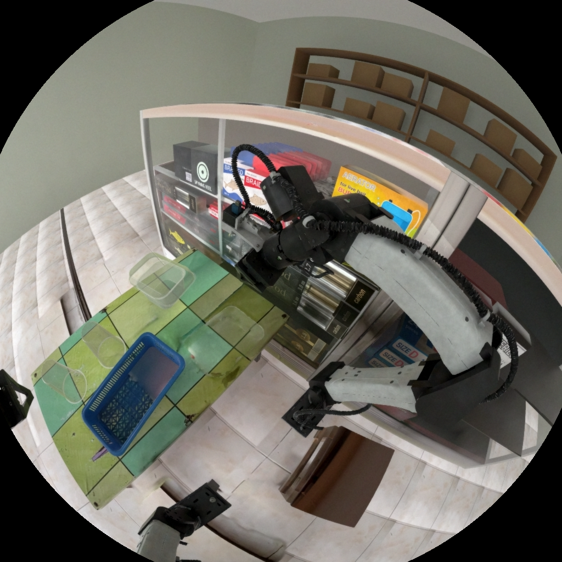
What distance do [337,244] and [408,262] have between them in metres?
0.077

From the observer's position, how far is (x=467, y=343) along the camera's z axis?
0.137 meters

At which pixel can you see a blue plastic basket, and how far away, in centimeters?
[146, 367], 46.0 centimeters

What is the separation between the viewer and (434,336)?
0.170 metres

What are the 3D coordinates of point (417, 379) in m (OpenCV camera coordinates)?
(0.175, 0.126, 0.212)

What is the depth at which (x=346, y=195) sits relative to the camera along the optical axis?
223 millimetres

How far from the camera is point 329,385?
354 mm

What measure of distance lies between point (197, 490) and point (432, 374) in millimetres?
519

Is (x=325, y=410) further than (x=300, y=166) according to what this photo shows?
Yes

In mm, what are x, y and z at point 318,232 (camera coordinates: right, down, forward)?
(39, -49, 212)

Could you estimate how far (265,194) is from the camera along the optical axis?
0.922ft

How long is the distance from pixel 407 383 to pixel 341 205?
0.232 m

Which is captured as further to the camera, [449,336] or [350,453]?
[350,453]

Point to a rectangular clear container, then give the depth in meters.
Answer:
(164, 277), 0.542 meters

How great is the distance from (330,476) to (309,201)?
0.779 m

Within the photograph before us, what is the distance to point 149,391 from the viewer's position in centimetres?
42.1

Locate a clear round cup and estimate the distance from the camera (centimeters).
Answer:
(67, 388), 29.4 centimeters

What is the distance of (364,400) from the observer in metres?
0.299

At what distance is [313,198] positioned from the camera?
260mm

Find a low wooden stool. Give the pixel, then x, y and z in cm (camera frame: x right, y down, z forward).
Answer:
(360, 471), at (27.1, 65.0, 48.2)

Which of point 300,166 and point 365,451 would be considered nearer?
point 300,166
